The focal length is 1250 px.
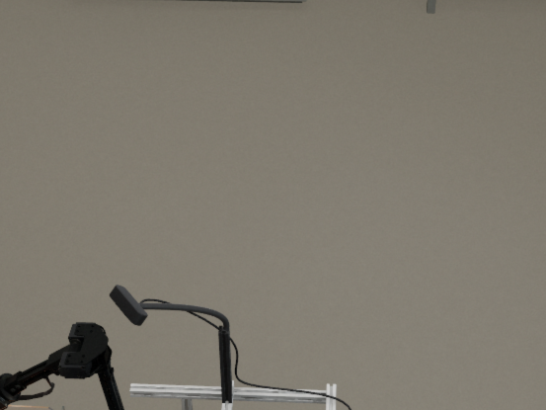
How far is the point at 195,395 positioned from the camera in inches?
101.75

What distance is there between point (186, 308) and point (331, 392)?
418 mm

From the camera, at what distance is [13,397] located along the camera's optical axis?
219.6cm

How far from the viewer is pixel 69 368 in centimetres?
205.7

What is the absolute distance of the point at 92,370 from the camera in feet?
6.836

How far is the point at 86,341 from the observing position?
2.093 metres

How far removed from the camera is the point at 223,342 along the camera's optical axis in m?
2.413

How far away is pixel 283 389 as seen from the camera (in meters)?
2.525

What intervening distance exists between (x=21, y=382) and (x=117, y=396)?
0.564 feet

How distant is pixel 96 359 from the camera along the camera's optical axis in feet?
6.826

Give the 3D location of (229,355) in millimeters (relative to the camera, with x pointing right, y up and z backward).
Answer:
(-84, -292, -2428)

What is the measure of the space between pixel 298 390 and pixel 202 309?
0.318 meters

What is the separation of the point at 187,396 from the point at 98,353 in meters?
0.545

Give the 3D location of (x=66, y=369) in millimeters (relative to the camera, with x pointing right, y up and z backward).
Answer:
(-341, -272, -2062)

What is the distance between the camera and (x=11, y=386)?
2.181 m

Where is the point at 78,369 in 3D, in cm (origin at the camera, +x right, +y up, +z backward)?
(-32.0, -27.0, -205.6)

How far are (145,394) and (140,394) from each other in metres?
0.010
